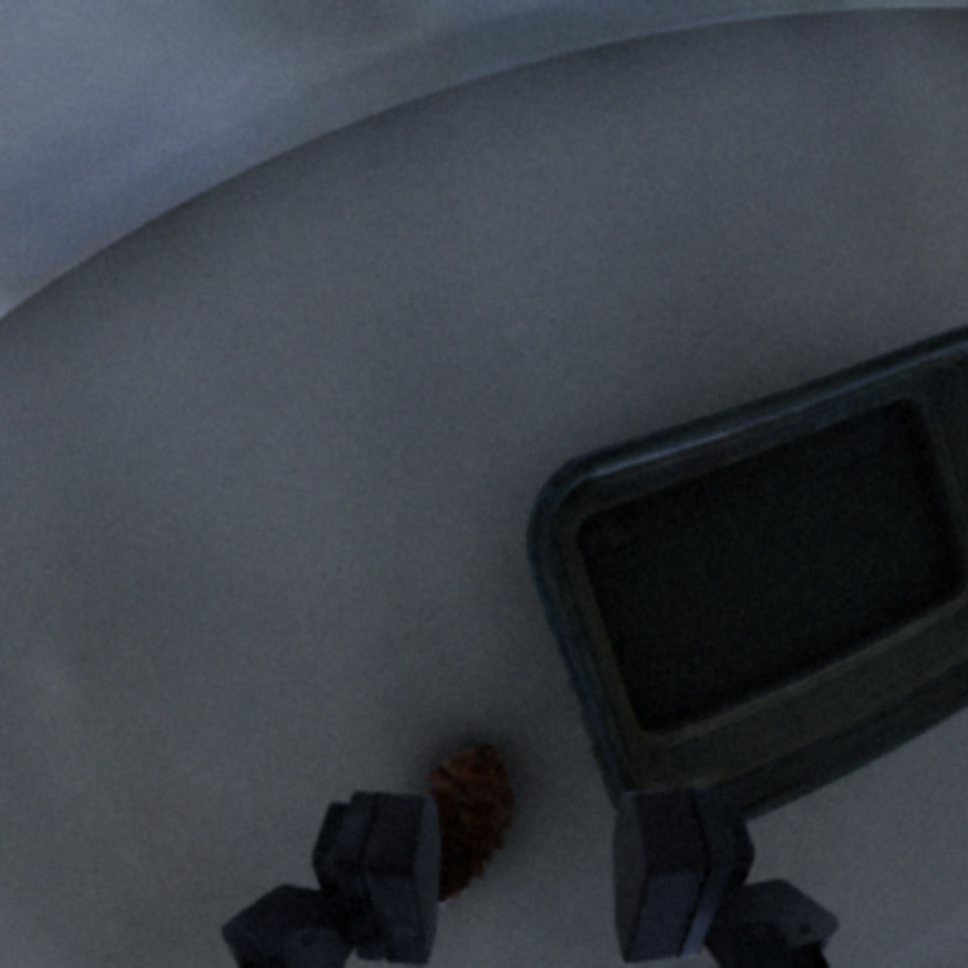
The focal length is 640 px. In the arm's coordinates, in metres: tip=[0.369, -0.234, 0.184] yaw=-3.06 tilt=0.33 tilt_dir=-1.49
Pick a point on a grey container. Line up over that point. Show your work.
Grey container: pixel (691, 659)
Where the gripper would land: (523, 707)
Error right in the image ≈ 0.059 m
Error up in the image ≈ 0.016 m
Image right, in the arm's axes = (cos(yaw), sin(yaw)) = (cos(-3.06), sin(-3.06)) = (-0.997, -0.082)
Image up, in the arm's axes = (-sin(yaw), cos(yaw)) = (0.082, -0.997)
Move = error right × image right + error up × image up = 0.059 × (-0.997, -0.082) + 0.016 × (0.082, -0.997) = (-0.058, -0.021) m
Goal = tip + move = (0.369, -0.234) + (-0.058, -0.021) = (0.311, -0.255) m
Length of the move = √((-0.058)² + (-0.021)²) = 0.062 m
Lined up to begin with (within 0.02 m)? 0.062 ≥ 0.02, so no
